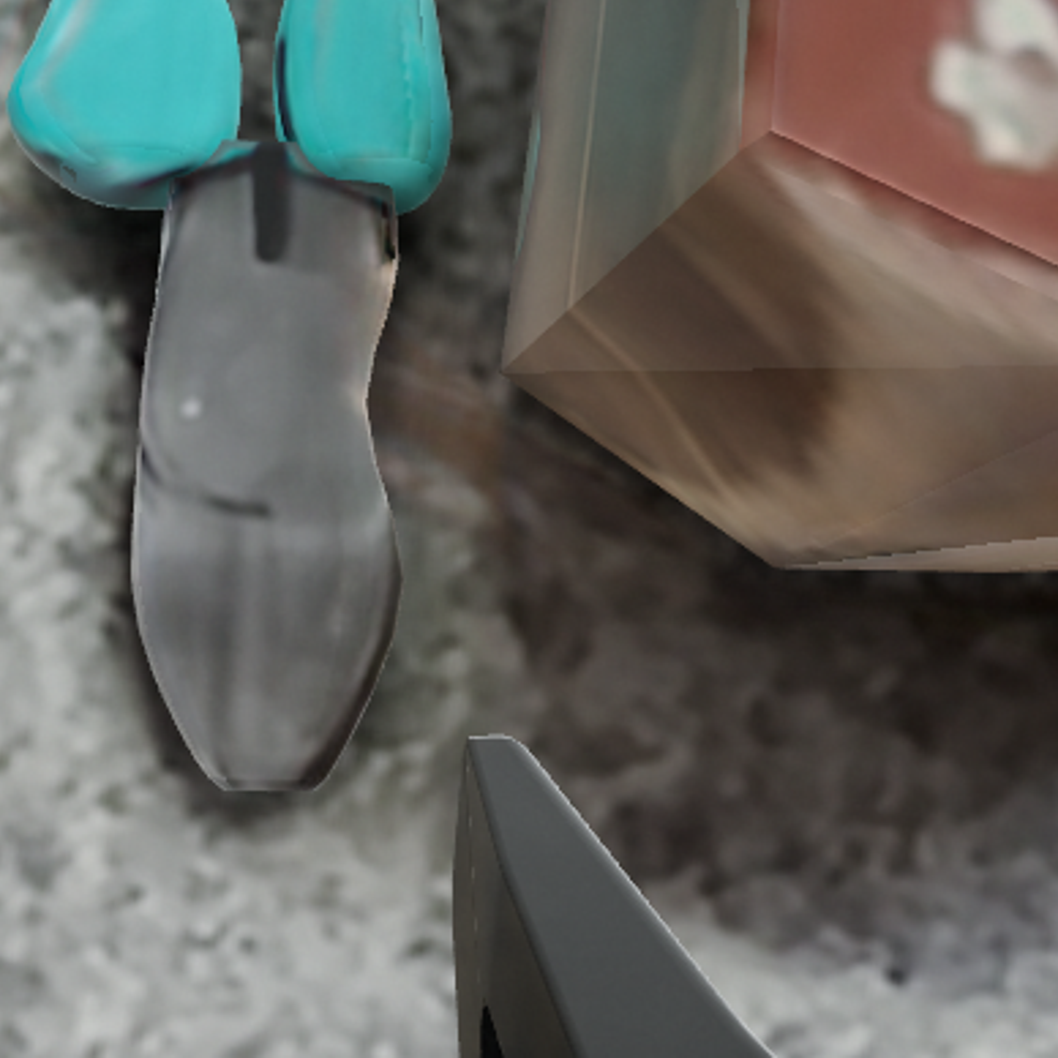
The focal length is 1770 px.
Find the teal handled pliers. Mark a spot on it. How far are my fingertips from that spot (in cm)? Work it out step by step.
Where the fingertips would meet: at (152, 813), depth ~ 10.5 cm
Teal handled pliers: at (271, 233), depth ~ 14.1 cm
Ahead = object depth - fingertip depth = 14.1 - 10.5 = 3.6 cm
Right of the fingertips ~ 0.7 cm
Down from the fingertips ~ -4.0 cm
Total distance = sqrt(ahead**2 + right**2 + down**2) = sqrt(3.6**2 + 0.7**2 + (-4.0)**2) = 5.4 cm
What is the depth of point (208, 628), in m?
0.138
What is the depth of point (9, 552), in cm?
15.1
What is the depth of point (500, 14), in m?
0.159
